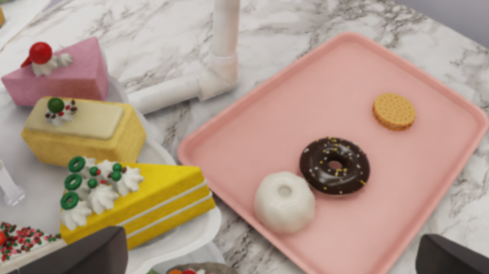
which nearer the yellow cake slice located at column 101, row 188 or the round golden-tan baked treat located at column 392, row 104: yellow cake slice
depth of the chocolate donut located at column 350, row 156 (millimetres): 411
the chocolate donut located at column 350, row 156 grip opening (millimetres): 69
